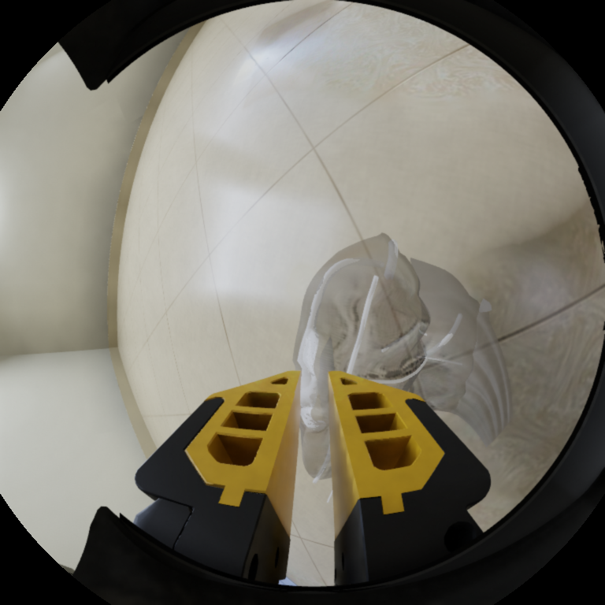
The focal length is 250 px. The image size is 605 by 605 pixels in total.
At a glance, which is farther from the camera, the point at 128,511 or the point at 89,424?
the point at 89,424

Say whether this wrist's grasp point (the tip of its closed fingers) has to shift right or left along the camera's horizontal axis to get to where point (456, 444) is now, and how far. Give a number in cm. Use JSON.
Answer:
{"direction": "right", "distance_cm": 2.8}

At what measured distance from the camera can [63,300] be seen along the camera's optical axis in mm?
1127

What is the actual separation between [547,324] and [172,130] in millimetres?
1162

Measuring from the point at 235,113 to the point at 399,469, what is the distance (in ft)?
1.964

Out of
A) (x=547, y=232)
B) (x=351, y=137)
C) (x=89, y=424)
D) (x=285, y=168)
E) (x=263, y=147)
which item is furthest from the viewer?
(x=89, y=424)

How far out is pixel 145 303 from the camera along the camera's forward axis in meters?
0.807

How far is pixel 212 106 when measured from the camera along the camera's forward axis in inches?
19.40

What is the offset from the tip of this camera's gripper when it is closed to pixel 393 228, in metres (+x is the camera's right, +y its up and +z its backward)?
(0.084, 0.103, -0.127)

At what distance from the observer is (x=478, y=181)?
0.531 feet

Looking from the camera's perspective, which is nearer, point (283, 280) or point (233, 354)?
point (283, 280)

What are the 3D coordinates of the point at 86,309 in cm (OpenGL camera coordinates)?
(-154.4, -4.8, -128.4)

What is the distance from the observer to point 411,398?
6.2 cm

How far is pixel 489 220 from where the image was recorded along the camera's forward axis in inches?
6.31

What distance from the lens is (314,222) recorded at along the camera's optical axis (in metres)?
0.283

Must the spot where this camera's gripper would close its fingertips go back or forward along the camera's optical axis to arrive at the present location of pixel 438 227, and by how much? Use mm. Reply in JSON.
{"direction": "forward", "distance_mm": 98}

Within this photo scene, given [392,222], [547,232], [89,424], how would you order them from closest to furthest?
1. [547,232]
2. [392,222]
3. [89,424]

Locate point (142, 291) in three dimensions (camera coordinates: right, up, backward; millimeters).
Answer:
(-630, 45, -833)

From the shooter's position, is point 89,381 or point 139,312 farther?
point 89,381

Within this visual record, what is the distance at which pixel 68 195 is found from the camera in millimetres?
931

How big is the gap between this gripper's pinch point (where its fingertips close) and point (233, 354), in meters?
0.334

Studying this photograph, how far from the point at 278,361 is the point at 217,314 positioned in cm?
16.8

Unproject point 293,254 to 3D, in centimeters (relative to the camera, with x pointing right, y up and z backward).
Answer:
(-1.1, 6.1, -30.6)

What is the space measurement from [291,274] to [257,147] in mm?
240

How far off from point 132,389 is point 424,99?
173.8 centimetres

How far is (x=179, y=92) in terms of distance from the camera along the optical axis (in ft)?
2.546

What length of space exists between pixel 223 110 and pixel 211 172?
0.602 feet
